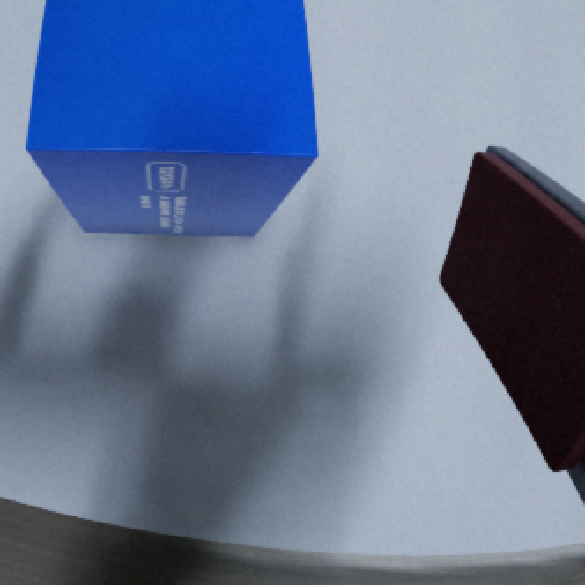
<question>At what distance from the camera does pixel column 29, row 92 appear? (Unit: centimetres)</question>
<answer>About 20.0 centimetres.</answer>
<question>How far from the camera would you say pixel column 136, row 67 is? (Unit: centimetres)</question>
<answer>It's about 11.6 centimetres away.</answer>
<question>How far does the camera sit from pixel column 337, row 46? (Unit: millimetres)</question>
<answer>It's 237 millimetres away.</answer>
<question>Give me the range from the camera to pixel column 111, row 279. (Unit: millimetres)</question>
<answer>Looks like 202 millimetres.</answer>
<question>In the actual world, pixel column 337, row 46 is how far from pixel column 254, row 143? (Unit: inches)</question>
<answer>Just about 5.8 inches.</answer>
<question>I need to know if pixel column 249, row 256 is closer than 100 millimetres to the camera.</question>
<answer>No</answer>
